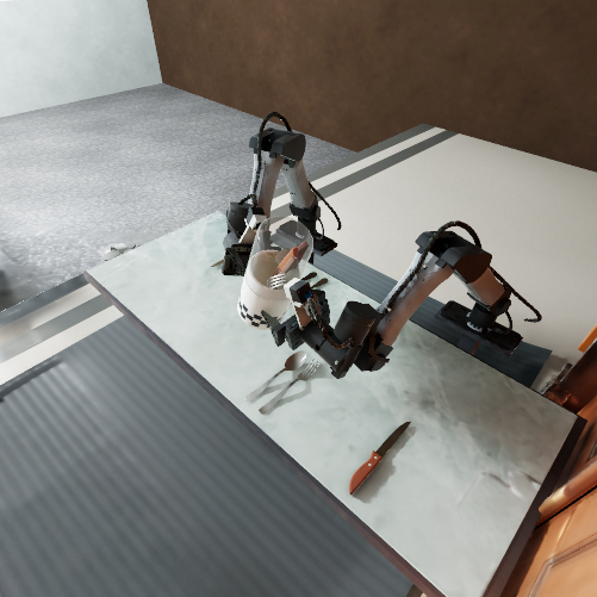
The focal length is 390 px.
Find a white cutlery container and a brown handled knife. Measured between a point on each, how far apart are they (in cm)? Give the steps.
White cutlery container: pixel (254, 303), depth ≈ 78.5 cm
Brown handled knife: pixel (361, 471), depth ≈ 74.3 cm
Difference across the image ≈ 38.8 cm
Depth difference = 78.5 − 74.3 = 4.2 cm
Distance = √(difference across the image² + depth difference²) = √(38.8² + 4.2²) = 39.0 cm
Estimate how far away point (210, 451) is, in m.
1.115
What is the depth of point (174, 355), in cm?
95.3
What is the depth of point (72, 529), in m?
0.966
